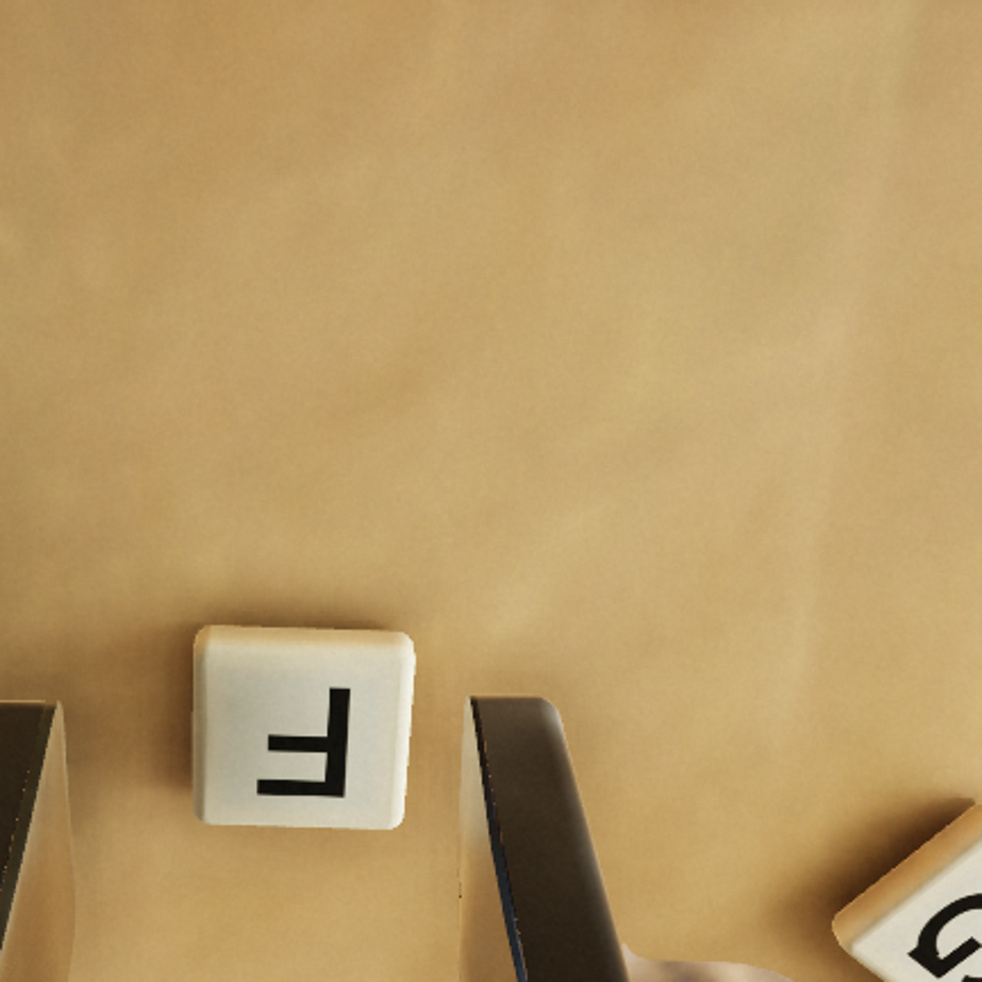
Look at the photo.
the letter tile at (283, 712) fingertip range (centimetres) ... 1.0
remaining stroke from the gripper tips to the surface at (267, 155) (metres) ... 0.015
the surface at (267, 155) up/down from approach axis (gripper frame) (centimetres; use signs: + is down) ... -4.8
